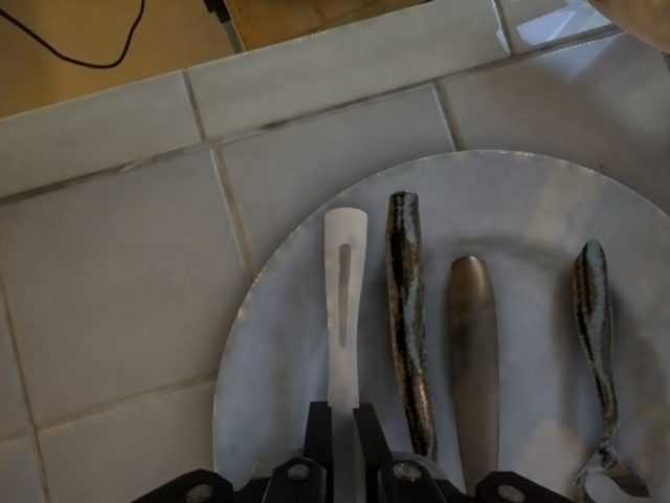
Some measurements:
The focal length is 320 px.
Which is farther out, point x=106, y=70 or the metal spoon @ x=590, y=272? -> point x=106, y=70
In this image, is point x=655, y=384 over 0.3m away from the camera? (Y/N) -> N
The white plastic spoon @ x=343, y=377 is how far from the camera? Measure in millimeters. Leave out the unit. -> 106
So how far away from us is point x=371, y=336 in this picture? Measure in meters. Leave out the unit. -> 0.136
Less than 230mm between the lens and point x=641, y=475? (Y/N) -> Y
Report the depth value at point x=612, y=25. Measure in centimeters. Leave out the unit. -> 16.2
